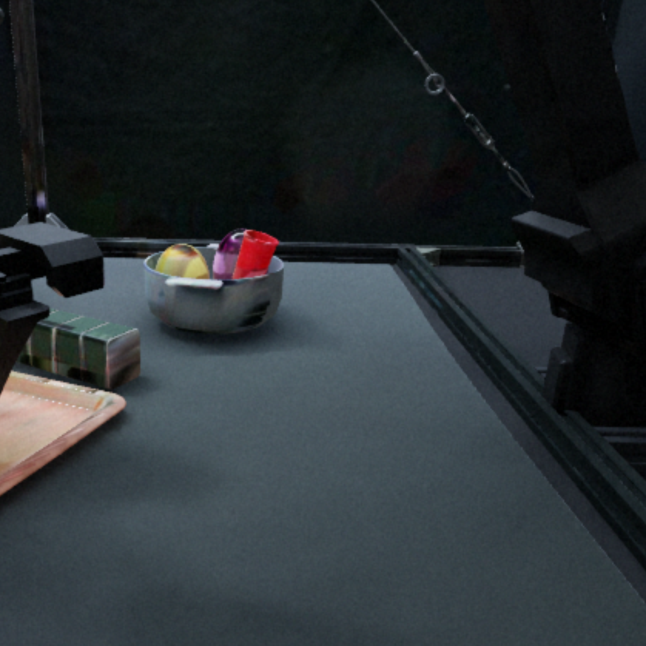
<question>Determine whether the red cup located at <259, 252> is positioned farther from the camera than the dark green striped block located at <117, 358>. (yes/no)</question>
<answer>Yes.</answer>
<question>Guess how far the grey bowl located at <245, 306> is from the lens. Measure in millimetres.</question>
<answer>593</answer>
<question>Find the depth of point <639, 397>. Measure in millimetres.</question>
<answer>454</answer>
